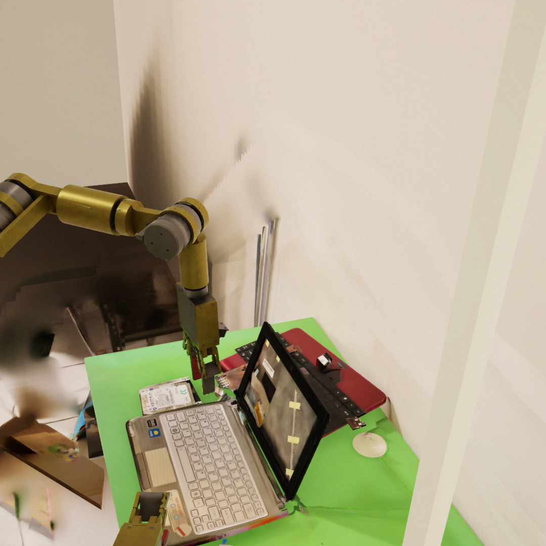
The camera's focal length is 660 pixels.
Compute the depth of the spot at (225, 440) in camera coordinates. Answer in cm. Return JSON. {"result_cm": 113}
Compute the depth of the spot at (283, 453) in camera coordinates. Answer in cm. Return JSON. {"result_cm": 106}
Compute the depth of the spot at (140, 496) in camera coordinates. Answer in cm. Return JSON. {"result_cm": 72}
